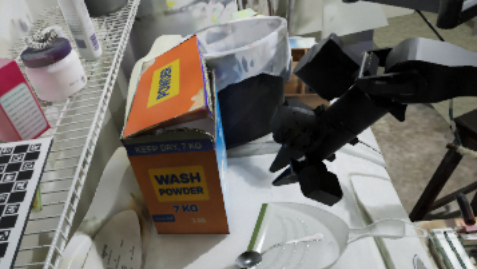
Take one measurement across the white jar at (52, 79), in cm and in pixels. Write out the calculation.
True size: about 10.0 cm
Opposite edges: (33, 87), (82, 69)
Size in the image = sqrt((82 - 33)^2 + (87 - 69)^2) = 52 px
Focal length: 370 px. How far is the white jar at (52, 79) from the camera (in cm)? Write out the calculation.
Depth = focal length * true size / size in the image = 370 * 10.0 / 52 = 71.2 cm
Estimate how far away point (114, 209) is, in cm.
74.7
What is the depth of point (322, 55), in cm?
45.9
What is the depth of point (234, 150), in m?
0.99
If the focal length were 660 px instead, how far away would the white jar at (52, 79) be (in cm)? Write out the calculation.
Depth = focal length * true size / size in the image = 660 * 10.0 / 52 = 126.9 cm
